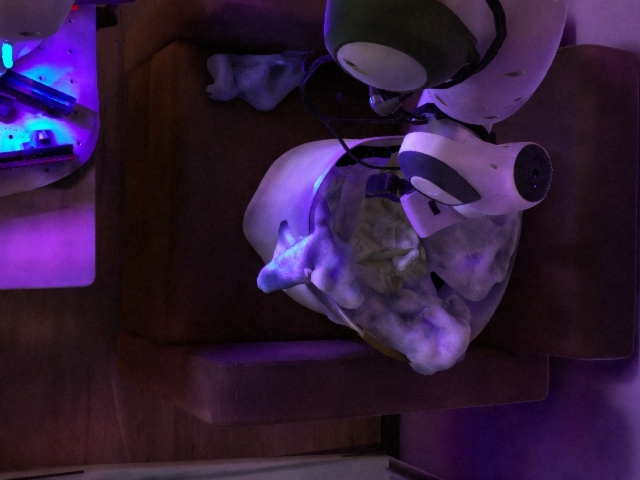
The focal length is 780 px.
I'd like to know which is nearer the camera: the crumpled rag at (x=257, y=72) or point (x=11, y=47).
point (x=11, y=47)
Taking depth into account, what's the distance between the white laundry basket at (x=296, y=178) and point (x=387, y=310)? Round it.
approx. 0.3 metres
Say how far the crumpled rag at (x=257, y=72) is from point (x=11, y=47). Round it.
approx. 0.6 metres
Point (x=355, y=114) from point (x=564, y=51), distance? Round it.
approx. 0.4 metres
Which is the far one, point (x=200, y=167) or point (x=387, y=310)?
point (x=200, y=167)
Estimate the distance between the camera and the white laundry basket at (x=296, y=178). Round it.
approx. 1.3 metres
